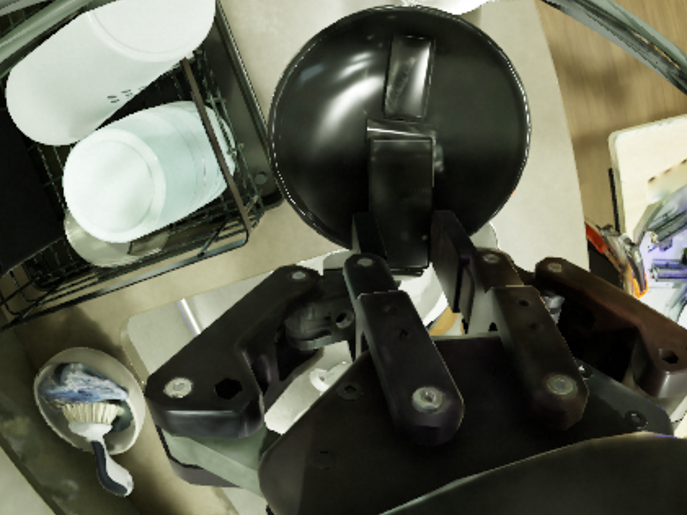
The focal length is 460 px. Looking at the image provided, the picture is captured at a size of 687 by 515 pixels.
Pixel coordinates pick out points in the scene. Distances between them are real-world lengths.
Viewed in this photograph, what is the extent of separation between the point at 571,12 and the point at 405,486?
109mm

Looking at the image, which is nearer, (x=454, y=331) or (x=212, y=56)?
(x=212, y=56)

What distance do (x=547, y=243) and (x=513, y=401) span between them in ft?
1.210

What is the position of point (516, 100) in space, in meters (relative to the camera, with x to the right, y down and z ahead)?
(0.061, -0.055, 0.147)

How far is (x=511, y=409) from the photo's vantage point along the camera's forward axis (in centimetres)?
7.9

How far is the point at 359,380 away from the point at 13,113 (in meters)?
0.322

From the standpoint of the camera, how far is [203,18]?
190 mm

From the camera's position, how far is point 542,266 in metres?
0.123

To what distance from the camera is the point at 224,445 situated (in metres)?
0.079

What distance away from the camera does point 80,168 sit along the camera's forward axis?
228 millimetres

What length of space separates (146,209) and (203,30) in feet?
0.341

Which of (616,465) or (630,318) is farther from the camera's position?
(630,318)

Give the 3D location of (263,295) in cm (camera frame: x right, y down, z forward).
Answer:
(-2.0, 0.9, 11.1)

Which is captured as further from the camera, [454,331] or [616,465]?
[454,331]

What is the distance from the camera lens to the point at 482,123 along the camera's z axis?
0.520ft

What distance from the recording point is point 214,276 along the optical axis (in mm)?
413

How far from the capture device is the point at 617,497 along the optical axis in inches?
1.33
